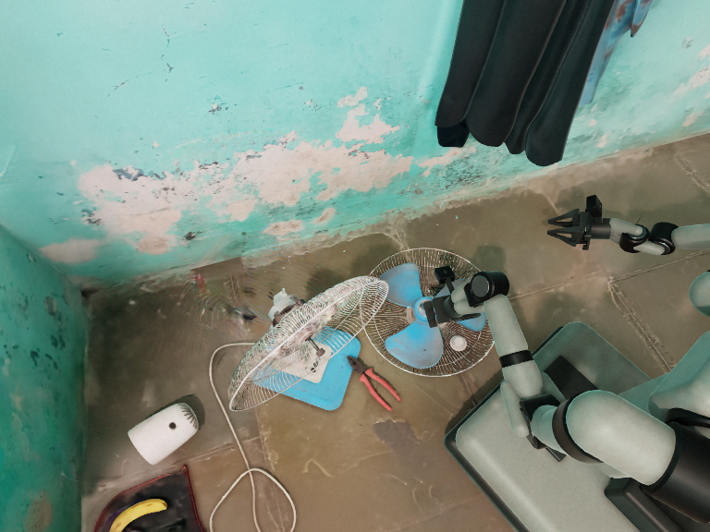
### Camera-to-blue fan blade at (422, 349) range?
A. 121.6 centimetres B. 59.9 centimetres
A

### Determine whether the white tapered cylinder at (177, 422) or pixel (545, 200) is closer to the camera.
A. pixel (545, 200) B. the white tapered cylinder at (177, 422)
B

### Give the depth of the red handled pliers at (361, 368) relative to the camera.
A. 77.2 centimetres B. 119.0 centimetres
B

